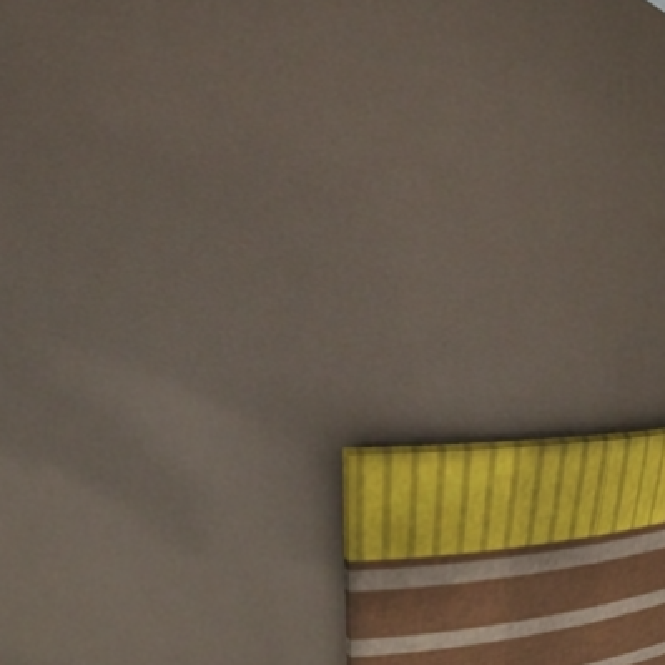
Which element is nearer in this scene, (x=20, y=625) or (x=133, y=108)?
(x=133, y=108)

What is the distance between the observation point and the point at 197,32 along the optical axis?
0.116 metres

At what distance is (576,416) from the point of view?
5.37 inches

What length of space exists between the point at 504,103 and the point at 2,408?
6.15 inches

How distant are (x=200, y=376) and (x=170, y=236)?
0.114 feet

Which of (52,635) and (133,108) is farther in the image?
(52,635)

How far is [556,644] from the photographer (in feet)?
0.475

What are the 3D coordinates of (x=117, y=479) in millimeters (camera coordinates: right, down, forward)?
(-59, 39, 132)

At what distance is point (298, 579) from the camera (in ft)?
0.458

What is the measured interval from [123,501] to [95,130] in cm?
9.6

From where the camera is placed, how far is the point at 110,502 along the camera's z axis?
0.133 meters

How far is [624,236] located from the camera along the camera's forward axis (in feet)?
0.423

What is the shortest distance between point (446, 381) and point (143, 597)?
10.9 centimetres

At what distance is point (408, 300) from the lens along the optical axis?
0.423 ft

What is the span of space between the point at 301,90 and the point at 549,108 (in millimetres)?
64

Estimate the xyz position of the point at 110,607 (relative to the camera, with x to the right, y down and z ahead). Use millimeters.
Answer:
(-70, 82, 139)

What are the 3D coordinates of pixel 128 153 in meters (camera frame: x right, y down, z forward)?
(-0.051, -0.043, 0.120)

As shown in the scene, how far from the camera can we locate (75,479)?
0.132 m

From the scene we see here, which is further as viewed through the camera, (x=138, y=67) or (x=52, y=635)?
(x=52, y=635)

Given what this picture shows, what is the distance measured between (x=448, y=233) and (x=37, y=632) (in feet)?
0.584

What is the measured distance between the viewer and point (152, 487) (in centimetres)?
13.3
